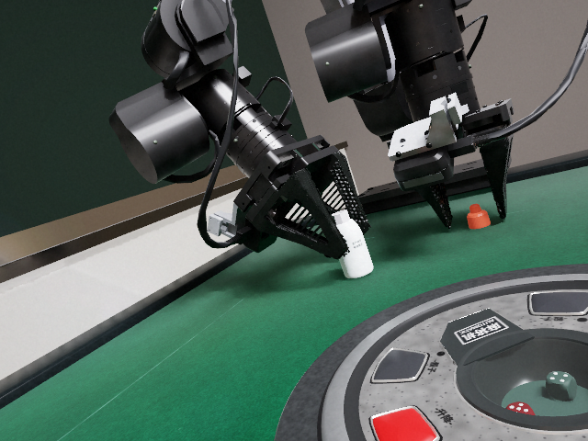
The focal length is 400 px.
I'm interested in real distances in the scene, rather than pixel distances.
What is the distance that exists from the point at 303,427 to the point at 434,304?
116mm

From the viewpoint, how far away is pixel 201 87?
36.8 cm

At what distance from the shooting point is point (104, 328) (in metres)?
0.440

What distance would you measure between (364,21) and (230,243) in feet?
0.765

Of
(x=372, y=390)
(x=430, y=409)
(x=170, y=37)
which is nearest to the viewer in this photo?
(x=430, y=409)

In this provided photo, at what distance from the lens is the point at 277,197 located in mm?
332

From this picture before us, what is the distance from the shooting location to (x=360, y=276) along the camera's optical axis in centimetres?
35.6

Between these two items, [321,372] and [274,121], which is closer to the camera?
[321,372]

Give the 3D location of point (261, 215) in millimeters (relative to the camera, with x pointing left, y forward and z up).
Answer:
(28, 347, 4)

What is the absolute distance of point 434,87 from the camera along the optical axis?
0.349 m

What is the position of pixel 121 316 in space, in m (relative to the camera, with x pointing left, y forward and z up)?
(0.203, 0.467, -0.113)

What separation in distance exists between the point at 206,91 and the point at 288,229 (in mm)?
148

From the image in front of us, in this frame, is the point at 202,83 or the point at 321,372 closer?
the point at 321,372

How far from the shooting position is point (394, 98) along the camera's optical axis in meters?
0.494

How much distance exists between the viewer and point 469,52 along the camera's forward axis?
1.309ft

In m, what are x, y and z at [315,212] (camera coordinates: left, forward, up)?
(-0.017, 0.332, 0.006)

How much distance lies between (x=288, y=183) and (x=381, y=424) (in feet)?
0.647

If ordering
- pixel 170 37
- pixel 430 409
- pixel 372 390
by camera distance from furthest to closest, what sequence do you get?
pixel 170 37
pixel 372 390
pixel 430 409

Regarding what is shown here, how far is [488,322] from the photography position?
0.217 metres

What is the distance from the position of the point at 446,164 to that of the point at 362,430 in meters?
0.204

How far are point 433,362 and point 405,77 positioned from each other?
259 mm

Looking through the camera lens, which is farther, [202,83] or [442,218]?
[442,218]

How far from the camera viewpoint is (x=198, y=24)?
0.335m
